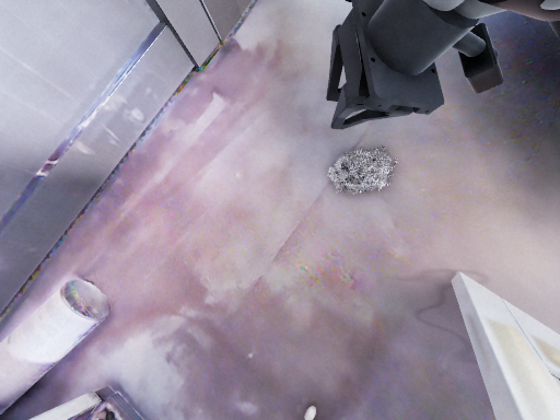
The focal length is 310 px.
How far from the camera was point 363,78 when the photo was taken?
235 mm

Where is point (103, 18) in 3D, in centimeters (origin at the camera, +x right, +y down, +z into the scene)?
(-18.1, -19.7, 31.5)

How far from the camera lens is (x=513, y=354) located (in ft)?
0.624

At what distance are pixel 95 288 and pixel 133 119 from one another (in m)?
0.222

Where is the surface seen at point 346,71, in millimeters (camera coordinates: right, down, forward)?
(53, -111, 246)

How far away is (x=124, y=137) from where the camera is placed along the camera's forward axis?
0.402 m

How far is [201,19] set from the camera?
386mm

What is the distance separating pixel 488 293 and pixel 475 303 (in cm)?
6.8

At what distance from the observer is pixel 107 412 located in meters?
0.345

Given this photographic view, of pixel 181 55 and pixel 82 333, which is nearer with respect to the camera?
pixel 82 333

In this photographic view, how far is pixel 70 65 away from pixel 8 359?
12.63 inches

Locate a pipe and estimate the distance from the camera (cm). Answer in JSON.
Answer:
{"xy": [16, 377], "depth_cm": 33.7}

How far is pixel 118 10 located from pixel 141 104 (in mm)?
104

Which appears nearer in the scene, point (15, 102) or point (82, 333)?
point (15, 102)

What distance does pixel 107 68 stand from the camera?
348 mm

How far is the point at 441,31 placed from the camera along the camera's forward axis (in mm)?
192

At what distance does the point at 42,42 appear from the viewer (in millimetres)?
285

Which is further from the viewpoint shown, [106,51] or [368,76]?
[106,51]
